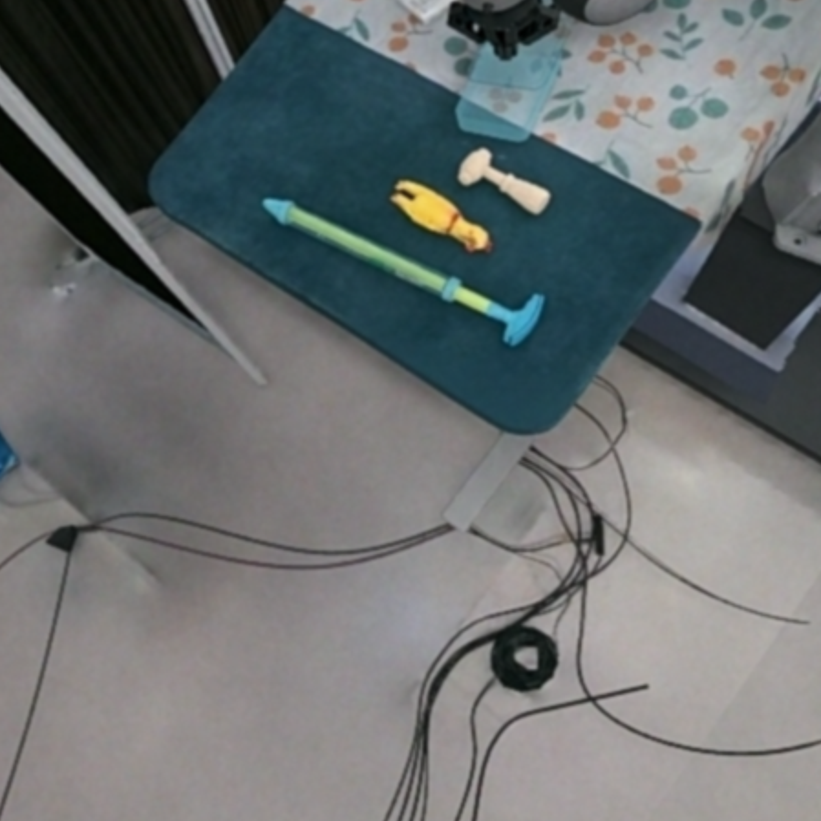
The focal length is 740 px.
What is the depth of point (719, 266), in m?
1.04
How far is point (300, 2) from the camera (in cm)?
116.7
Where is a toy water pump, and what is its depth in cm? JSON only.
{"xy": [304, 218], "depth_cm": 101.9}
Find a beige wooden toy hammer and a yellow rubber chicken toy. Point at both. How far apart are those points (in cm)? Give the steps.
Beige wooden toy hammer: at (527, 191), depth ≈ 95.3 cm
Yellow rubber chicken toy: at (439, 216), depth ≈ 96.4 cm
Gap in the image plane ≈ 11.5 cm
Depth gap = 96.4 − 95.3 = 1.1 cm
Distance = √(gap in the image plane² + depth gap²) = √(11.5² + 1.1²) = 11.6 cm
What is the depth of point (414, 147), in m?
1.05
